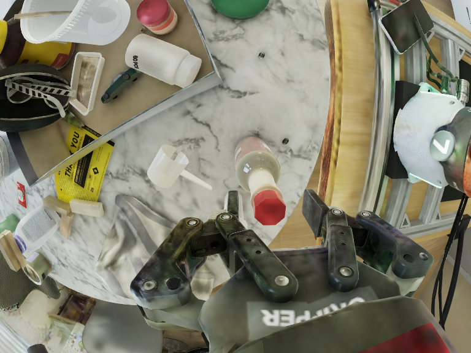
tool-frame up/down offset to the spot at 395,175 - down: 1.1 in
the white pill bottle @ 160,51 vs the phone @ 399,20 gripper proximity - the white pill bottle
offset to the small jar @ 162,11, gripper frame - left: 4.5 in, up: 7.7 in, forward: 4.1 in
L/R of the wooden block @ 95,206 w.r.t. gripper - left
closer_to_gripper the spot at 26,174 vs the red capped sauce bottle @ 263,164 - the red capped sauce bottle @ 263,164
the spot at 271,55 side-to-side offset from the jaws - right: 1.0 in
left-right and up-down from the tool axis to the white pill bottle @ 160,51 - left: 4.6 in, up: 5.6 in
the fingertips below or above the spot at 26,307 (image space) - above
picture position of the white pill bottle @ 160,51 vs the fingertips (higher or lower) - higher
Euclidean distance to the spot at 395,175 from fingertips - 11.3 in
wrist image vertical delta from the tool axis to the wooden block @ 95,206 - down: 3.5 in
